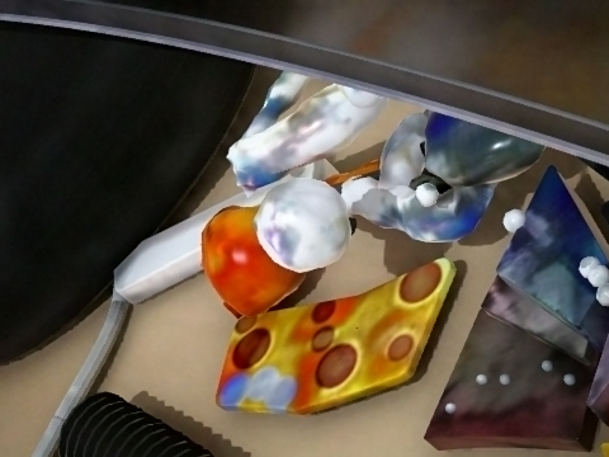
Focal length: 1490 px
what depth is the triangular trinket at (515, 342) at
15.3 inches.
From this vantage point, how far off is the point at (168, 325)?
Its depth is about 19.9 inches.
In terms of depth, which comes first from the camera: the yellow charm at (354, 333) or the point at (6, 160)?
The nearer one is the yellow charm at (354, 333).
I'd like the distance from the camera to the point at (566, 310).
It's about 14.5 inches away.
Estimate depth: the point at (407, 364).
Estimated at 16.0 inches.
